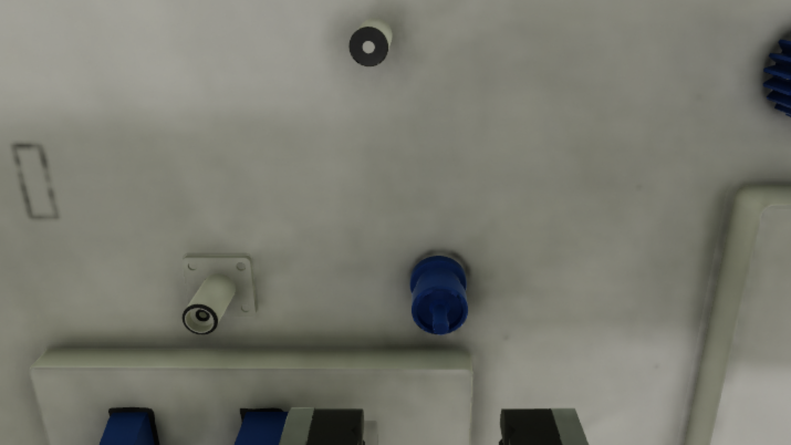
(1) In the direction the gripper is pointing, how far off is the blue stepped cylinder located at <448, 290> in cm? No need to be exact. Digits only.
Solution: 2
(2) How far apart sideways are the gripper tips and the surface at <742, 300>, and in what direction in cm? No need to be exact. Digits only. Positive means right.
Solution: +7
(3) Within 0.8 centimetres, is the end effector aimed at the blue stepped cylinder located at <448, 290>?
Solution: no
